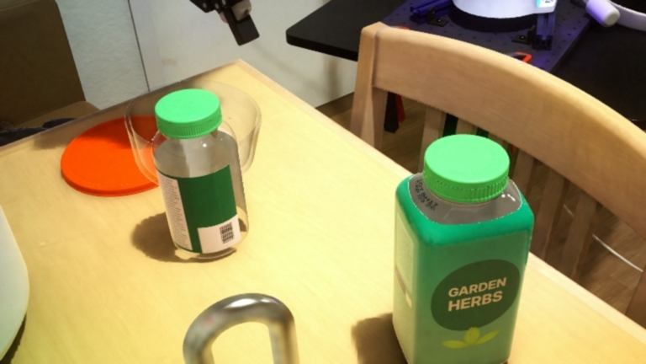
> Depth of the small bottle @ (213, 196) from the viewer in cm? A rough figure will do. Just the number.
64
> From this vantage point, how far off is the large green bottle @ (433, 238) in cm? A rough figure will do. Just the number.
47
> How far into the scene is pixel (13, 159), counting from the camera in cm? A rough figure will do. Just the number.
85
> How much distance lies between the large green bottle @ (433, 238) and the small bottle @ (213, 196), point to point in cm? A rough figure will do. Just the number.
25
> Which one is closer up, pixel (304, 252) or pixel (631, 86)?
pixel (304, 252)
